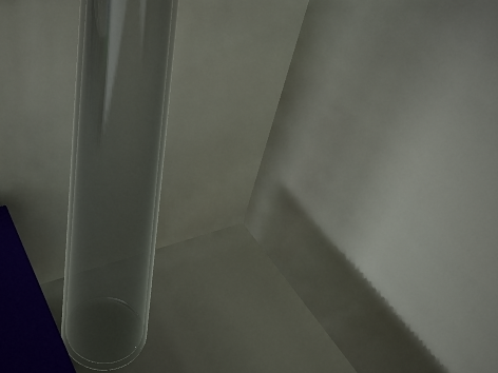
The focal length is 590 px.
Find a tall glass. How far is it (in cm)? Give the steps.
Position in the image: (118, 176)
Opposite edges: (69, 181), (161, 186)
Size in the image = sqrt((161 - 69)**2 + (186 - 181)**2) = 92 px
Real size ~ 3.5 cm
Distance = focal length * real size / size in the image = 590 * 3.5 / 92 = 22.4 cm
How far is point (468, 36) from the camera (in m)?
0.206
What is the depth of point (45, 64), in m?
0.233
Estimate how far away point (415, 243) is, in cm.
25.1
